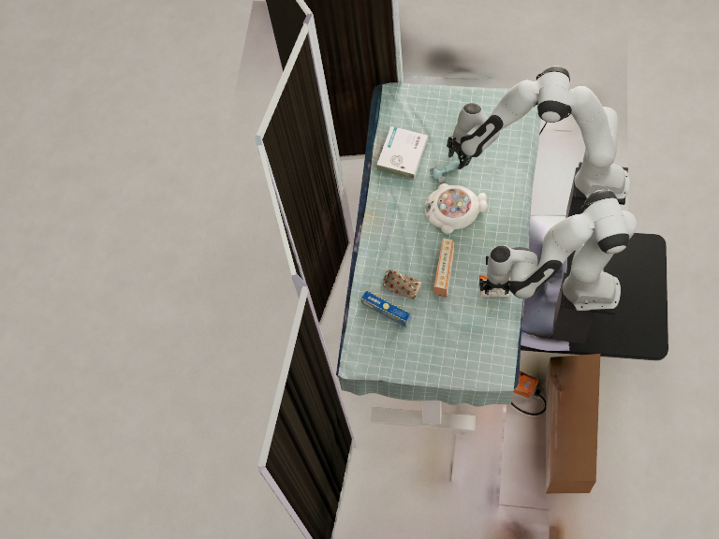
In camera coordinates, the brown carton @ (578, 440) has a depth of 4.2 m.
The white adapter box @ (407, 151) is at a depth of 4.2 m.
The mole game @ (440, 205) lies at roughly 4.1 m from the camera.
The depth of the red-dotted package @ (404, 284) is 3.9 m.
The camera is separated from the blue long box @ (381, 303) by 3.9 m.
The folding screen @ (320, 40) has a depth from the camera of 4.2 m.
